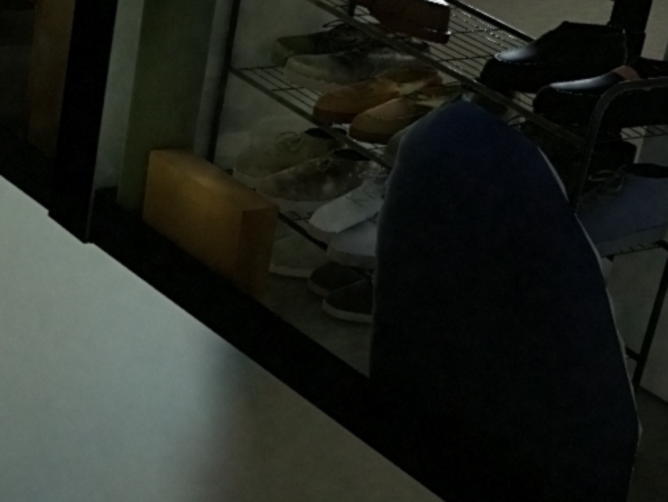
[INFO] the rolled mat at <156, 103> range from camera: 3.13 meters
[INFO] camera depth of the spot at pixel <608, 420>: 2.49 meters
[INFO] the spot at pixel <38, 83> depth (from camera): 3.42 meters
